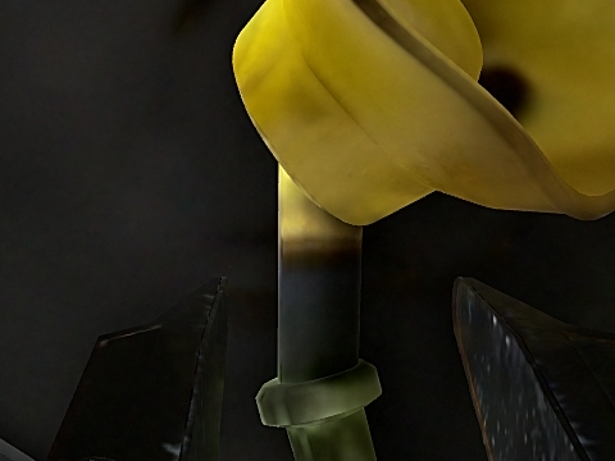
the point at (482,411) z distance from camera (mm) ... 114
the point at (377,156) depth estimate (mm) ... 121
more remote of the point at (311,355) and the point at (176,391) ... point at (311,355)
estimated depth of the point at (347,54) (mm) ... 104
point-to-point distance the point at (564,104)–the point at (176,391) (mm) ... 77
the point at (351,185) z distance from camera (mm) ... 126
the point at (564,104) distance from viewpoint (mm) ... 136
